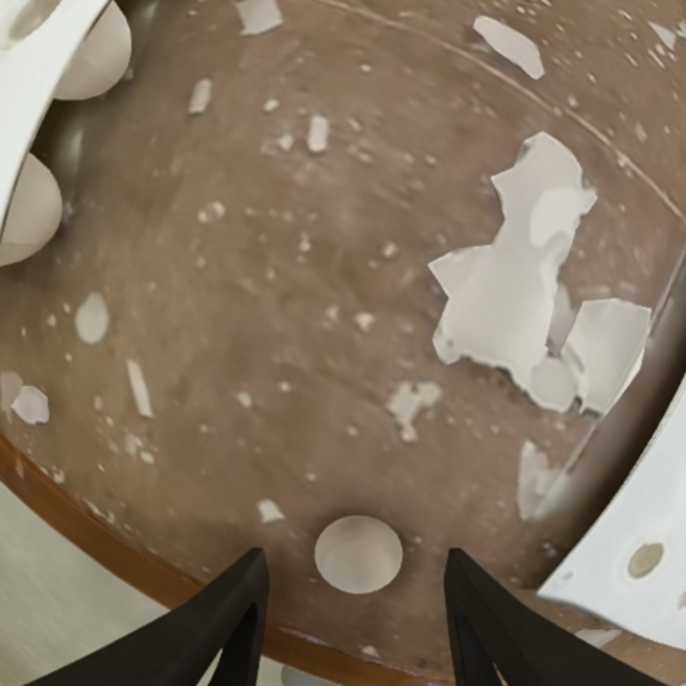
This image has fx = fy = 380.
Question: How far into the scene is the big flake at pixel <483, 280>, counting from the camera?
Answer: 97mm

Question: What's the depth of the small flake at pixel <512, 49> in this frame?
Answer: 91mm

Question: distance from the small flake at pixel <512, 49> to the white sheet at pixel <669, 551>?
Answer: 171mm

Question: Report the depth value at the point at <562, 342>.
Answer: 98mm

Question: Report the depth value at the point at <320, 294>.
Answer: 102mm

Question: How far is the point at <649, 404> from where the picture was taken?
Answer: 97mm

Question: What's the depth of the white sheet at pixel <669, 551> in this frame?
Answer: 79mm

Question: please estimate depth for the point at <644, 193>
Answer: 93mm

